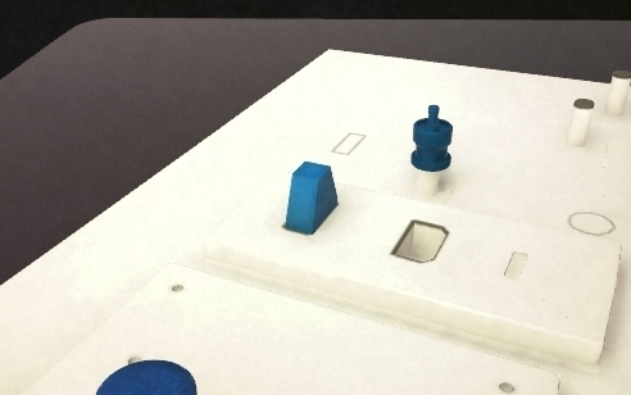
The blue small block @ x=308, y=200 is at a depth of 21.1 centimetres.
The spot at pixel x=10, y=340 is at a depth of 18.4 centimetres.
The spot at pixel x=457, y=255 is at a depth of 20.3 centimetres.
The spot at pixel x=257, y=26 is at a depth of 46.8 centimetres.
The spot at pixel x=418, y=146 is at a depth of 24.1 centimetres.
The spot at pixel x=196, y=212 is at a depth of 24.3 centimetres.
